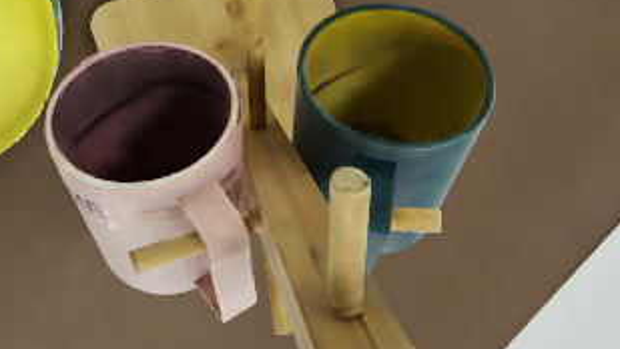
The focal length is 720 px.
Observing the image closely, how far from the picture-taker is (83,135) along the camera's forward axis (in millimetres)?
328

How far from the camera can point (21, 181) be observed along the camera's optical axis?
0.484 metres

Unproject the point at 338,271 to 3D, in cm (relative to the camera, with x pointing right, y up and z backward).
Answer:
(0.6, -2.5, -19.9)

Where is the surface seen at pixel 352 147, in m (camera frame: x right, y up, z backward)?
(0.016, 0.011, -0.294)

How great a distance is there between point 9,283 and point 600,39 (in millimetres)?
460

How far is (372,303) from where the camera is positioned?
0.712 ft

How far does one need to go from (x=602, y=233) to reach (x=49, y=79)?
0.433 m

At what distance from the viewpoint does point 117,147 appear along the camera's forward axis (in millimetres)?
358

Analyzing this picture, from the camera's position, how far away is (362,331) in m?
0.205

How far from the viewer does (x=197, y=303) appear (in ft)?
1.799

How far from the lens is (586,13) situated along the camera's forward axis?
1.741 feet

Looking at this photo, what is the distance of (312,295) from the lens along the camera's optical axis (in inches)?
8.76
